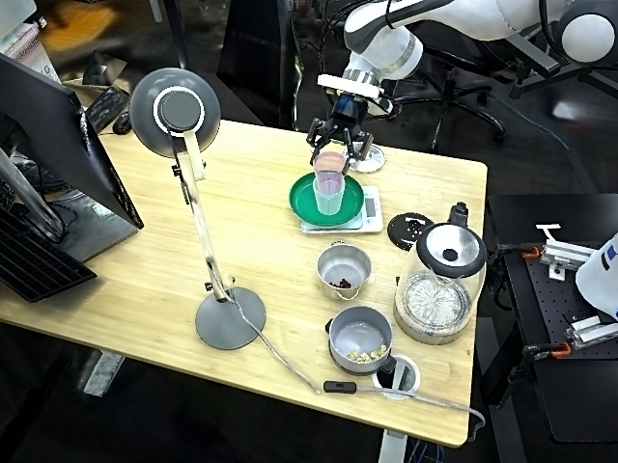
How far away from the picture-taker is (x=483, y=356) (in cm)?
170.0

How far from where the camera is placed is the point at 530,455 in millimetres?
1558

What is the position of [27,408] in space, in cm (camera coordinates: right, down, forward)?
(-97.3, 61.2, 165.1)

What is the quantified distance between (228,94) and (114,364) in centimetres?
172.9

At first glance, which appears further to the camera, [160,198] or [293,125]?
[293,125]

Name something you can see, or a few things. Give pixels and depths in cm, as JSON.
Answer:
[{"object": "glass kettle", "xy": [445, 290], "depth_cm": 82.9}, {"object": "desk lamp", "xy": [171, 128], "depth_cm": 73.7}, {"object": "pink cup", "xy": [323, 168], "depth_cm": 110.6}, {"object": "office chair", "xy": [483, 64], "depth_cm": 207.5}, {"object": "grey pot", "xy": [362, 324], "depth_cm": 99.7}, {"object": "monitor", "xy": [68, 147], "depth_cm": 86.3}]

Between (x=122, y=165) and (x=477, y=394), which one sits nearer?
(x=122, y=165)

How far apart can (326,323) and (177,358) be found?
12.32 inches

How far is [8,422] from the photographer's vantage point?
1595 mm

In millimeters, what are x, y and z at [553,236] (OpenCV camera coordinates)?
(621, 13, 1212)

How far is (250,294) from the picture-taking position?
1045mm

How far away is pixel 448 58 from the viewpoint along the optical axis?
6.917 ft

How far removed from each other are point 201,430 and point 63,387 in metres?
0.553

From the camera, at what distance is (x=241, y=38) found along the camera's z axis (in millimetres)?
1735

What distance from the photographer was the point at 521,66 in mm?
1177

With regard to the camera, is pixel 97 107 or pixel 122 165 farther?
pixel 97 107

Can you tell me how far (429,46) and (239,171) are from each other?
4.189ft

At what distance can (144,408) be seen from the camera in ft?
5.546
